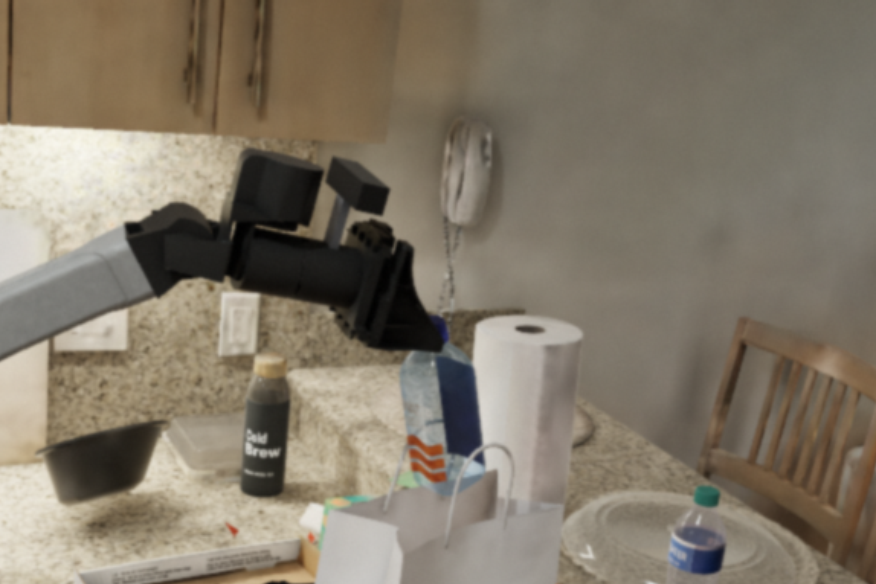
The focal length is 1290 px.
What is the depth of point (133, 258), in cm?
106.0
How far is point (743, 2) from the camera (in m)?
2.645
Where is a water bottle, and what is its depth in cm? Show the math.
Pixel: (446, 403)
Edges: (406, 424), (480, 414)
Span in pixels = sqrt((480 - 406)^2 + (424 - 414)^2) = 75 px
Actual span: about 7.3 cm
Distance = focal length * actual span / span in pixels = 1290 * 7.3 / 75 = 125.6 cm
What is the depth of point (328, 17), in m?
1.881
